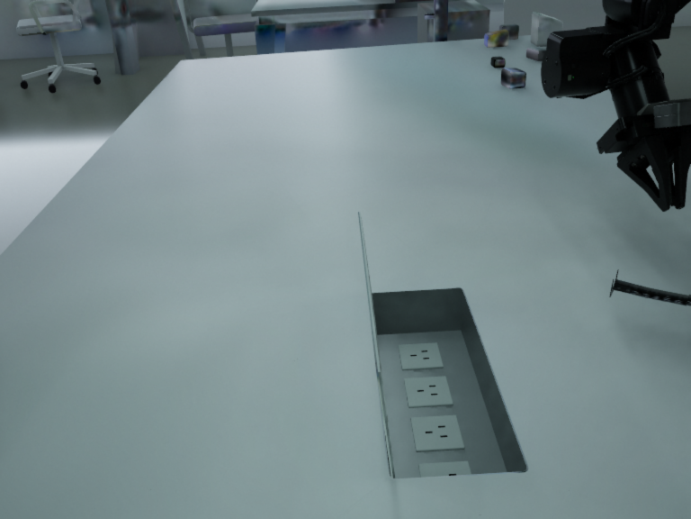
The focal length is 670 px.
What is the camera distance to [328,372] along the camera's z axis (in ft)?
2.196

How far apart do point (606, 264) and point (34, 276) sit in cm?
74.1

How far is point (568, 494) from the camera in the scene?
20.44 inches

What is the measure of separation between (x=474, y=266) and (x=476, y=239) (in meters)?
0.077

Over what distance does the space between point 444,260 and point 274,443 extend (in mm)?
374

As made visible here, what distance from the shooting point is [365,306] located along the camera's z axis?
77.5 cm

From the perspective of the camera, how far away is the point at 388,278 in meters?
0.830

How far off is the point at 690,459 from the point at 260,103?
129.1 centimetres

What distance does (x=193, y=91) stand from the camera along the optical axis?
1.749 meters

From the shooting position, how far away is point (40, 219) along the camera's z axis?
1049mm

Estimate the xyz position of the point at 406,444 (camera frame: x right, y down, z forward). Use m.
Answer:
(0.060, 0.184, 0.661)

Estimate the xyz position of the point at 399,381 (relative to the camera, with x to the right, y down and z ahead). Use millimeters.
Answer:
(60, 137, 749)

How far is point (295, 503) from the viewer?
525 mm

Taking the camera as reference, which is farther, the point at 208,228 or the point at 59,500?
the point at 208,228

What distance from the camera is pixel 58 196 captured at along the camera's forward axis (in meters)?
1.131

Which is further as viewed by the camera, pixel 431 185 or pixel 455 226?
pixel 431 185

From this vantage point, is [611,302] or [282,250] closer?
[611,302]
